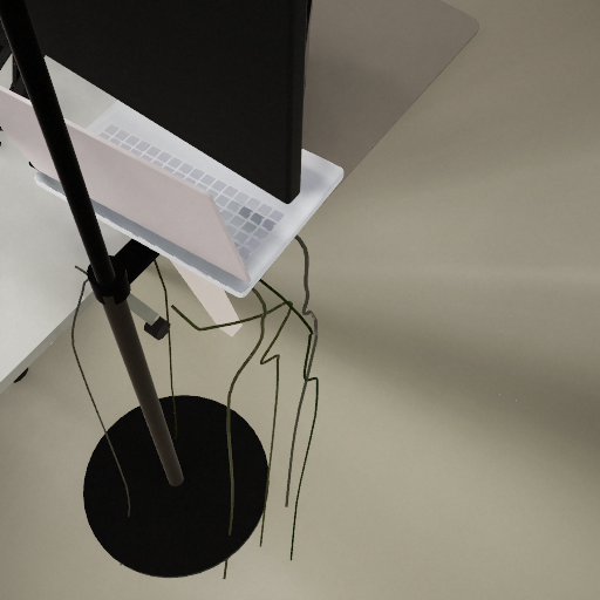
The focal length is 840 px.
In this image, the depth of the surface at [118, 130] is roughly 1183 mm.
The surface at [83, 115] appears at a camera distance of 1384 mm.
In this image, the depth of the surface at [11, 312] is roughly 1200 mm.
The camera's distance to the surface at [25, 125] comes out to 960 mm.
From the lens, the surface at [224, 172] is about 1147 mm away.
From the lens, the surface at [70, 223] is about 1278 mm away.
